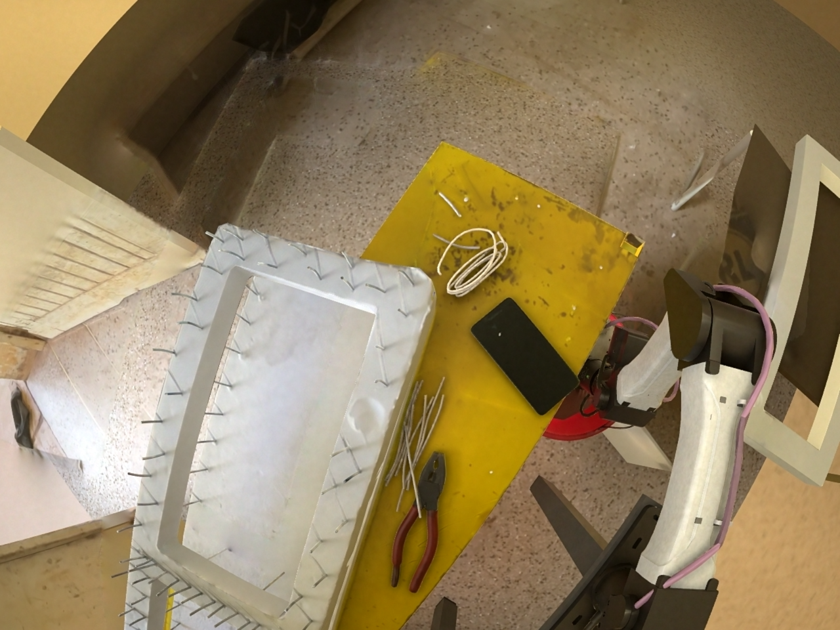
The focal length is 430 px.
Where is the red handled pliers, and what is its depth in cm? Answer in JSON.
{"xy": [430, 497], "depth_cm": 50.5}
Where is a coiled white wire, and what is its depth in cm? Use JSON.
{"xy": [460, 279], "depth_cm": 55.1}
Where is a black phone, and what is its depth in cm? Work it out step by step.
Location: (554, 381)
Edge pixels: (489, 312), (561, 400)
Size in the image = sqrt((561 - 489)^2 + (400 - 312)^2) = 114 px
Real size: about 14.5 cm
Distance = focal length * real size / size in the image = 430 * 14.5 / 114 = 54.7 cm
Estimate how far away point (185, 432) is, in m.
0.415
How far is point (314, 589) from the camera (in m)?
0.359
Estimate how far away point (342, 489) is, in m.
0.375
